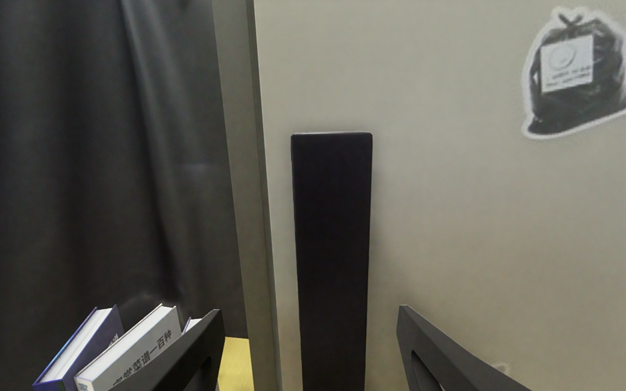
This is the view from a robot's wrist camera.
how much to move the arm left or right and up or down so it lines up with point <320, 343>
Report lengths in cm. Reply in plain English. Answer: It needs 0.4 centimeters to the right and 2.4 centimeters down.
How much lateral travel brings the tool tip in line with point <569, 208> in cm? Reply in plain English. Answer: 11.9 centimeters to the right, approximately.
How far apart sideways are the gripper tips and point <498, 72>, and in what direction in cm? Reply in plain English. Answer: About 7.9 centimeters to the right, I think.
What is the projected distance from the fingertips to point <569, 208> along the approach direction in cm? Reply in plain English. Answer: 3.5 centimeters forward.
